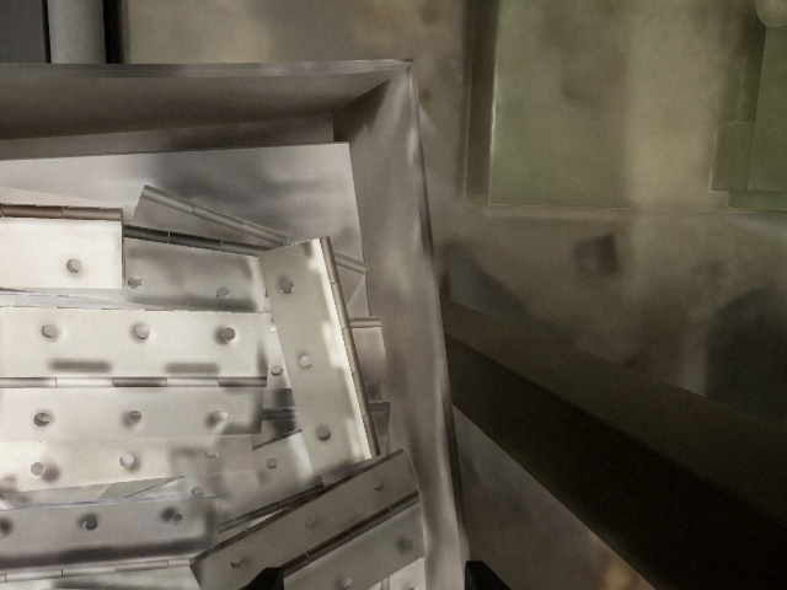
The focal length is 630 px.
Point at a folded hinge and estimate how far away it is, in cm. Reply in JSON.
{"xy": [314, 298], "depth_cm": 18.9}
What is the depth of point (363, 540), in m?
0.197
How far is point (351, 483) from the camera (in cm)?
19.4
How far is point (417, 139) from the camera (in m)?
0.139
